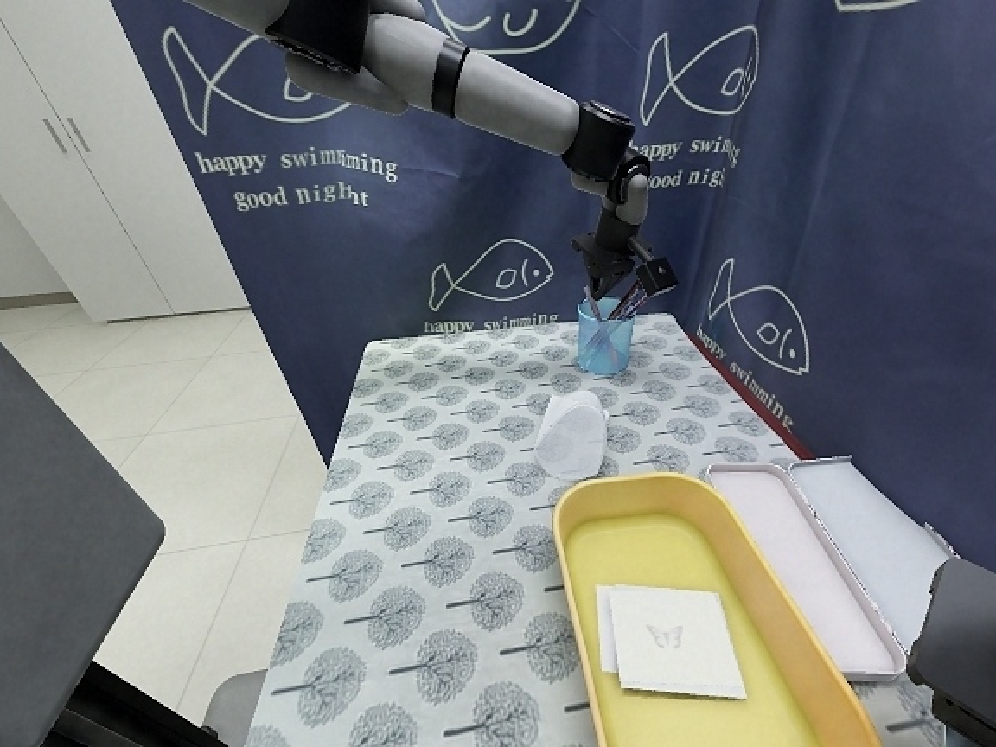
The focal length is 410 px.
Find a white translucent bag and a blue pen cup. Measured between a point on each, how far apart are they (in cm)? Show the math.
White translucent bag: at (559, 452), depth ≈ 51.4 cm
Blue pen cup: at (600, 355), depth ≈ 62.8 cm
Difference in the image plane ≈ 14.7 cm
Depth difference = 62.8 - 51.4 = 11.4 cm
Distance = sqrt(difference in the image plane^2 + depth difference^2) = sqrt(14.7^2 + 11.4^2) = 18.6 cm
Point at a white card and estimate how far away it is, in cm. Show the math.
Pixel: (656, 651)
Edges: (616, 638), (727, 638)
Size in the image = 727 - 616 = 111 px
True size ≈ 9.0 cm
Distance from the camera = focal length * true size / size in the image = 410 * 9.0 / 111 = 33.2 cm
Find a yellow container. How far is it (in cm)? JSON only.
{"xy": [673, 533], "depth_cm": 41.8}
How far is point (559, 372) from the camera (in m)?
0.661
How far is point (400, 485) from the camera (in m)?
0.485
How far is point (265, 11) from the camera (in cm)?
32.0
